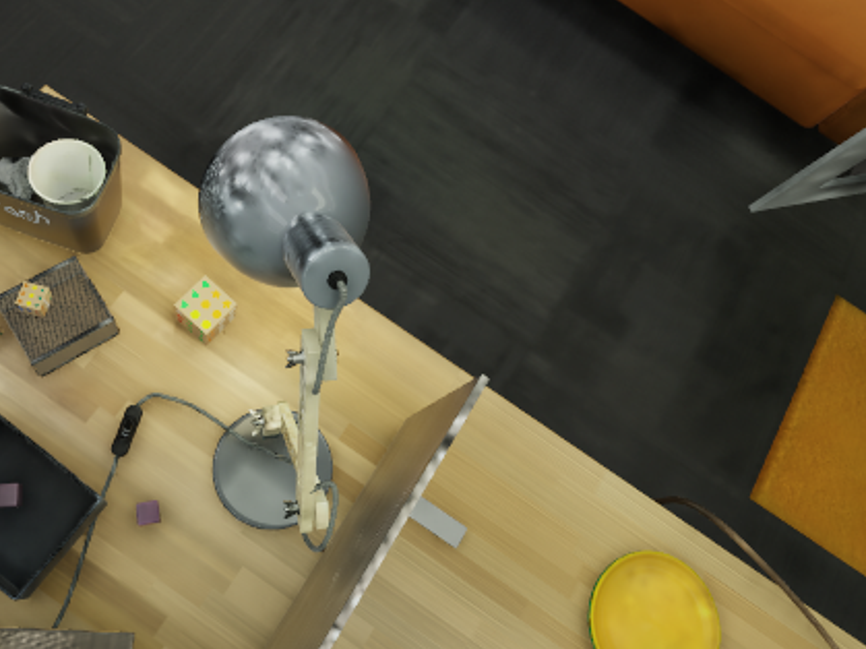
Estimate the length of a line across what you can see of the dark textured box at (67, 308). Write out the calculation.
Physical size ≈ 10.7 cm
Edges: (16, 339), (97, 291)
Size in pixels = √((97 − 16)² + (339 − 291)²) = 94 px
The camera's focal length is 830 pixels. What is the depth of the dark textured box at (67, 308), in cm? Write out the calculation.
Depth = focal length × physical size ÷ size in pixels = 830 × 10.7 ÷ 94 = 94.5 cm
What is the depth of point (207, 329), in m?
1.031
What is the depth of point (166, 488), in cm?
101.4
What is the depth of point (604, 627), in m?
1.040
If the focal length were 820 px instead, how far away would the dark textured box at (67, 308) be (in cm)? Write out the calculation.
Depth = focal length × physical size ÷ size in pixels = 820 × 10.7 ÷ 94 = 93.3 cm
